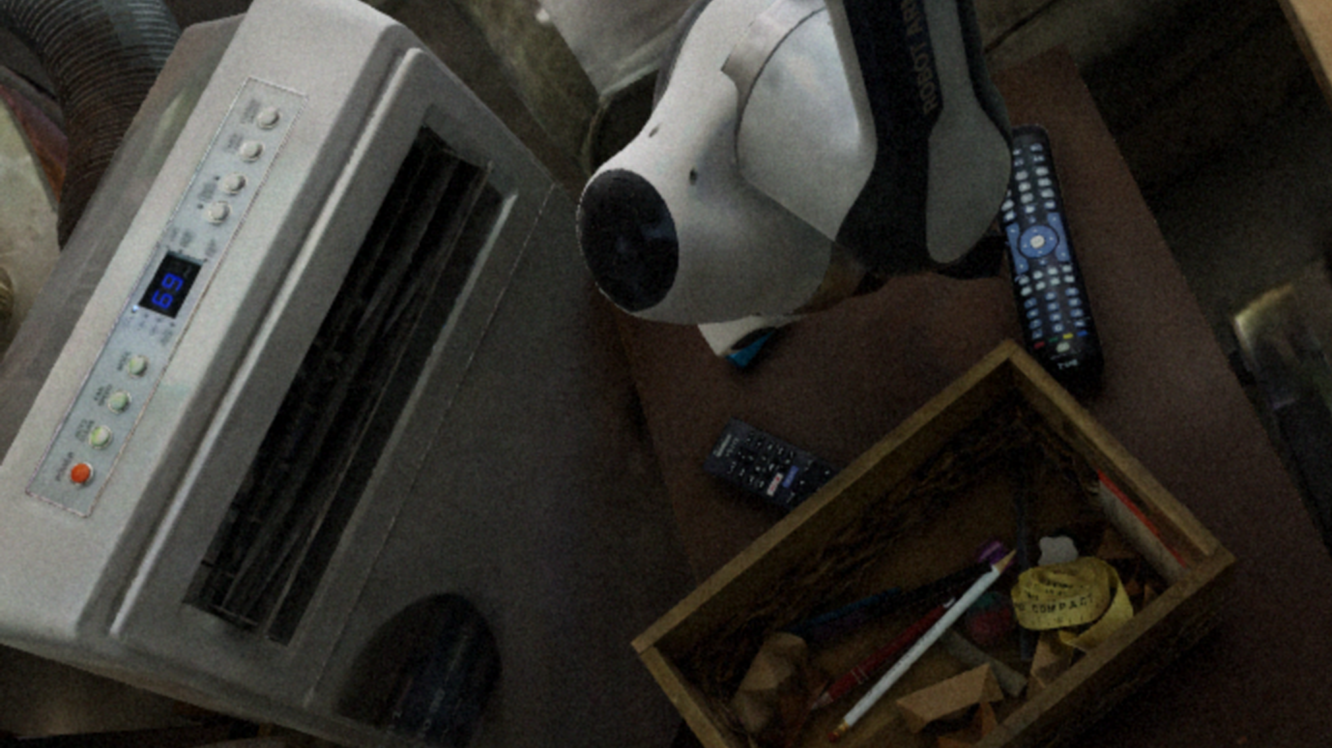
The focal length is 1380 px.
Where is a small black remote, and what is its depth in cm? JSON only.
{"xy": [789, 488], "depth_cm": 96.4}
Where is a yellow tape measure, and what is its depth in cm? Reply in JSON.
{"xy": [1075, 578], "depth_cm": 86.3}
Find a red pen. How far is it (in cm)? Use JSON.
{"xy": [897, 644], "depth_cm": 90.3}
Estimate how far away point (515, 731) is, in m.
1.20
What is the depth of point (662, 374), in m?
1.05
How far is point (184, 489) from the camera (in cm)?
86.2
